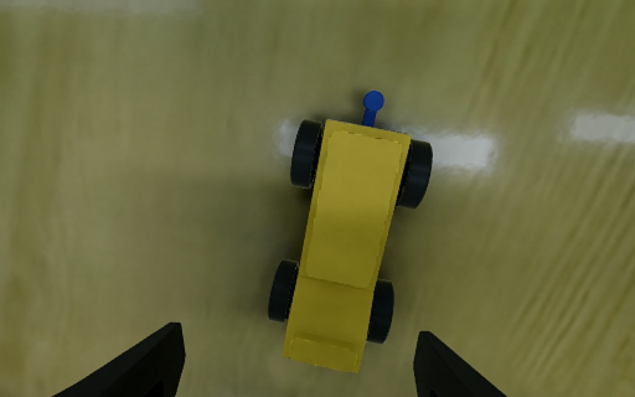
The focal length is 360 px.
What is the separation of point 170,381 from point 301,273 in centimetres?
6.2

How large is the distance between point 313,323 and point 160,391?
0.062 meters

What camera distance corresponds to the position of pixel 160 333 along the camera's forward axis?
9.2 centimetres

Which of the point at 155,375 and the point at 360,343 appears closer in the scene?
the point at 155,375

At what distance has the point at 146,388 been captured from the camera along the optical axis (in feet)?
0.268

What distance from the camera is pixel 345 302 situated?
142 mm

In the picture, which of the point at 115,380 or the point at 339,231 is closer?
the point at 115,380

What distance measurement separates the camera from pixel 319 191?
0.131 metres

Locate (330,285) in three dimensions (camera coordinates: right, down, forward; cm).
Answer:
(0.5, 3.5, 14.3)

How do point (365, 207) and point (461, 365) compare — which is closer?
point (461, 365)

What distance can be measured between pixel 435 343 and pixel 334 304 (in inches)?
2.16

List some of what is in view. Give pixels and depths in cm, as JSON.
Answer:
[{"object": "black wheel", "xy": [305, 139], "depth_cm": 13.3}]

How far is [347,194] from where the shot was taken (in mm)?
130

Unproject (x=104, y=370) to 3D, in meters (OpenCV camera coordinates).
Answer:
(-0.043, 0.035, 0.073)

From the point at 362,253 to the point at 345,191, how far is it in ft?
0.081

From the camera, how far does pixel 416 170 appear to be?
0.131 meters

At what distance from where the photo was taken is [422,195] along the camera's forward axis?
133 millimetres

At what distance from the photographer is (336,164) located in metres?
0.128
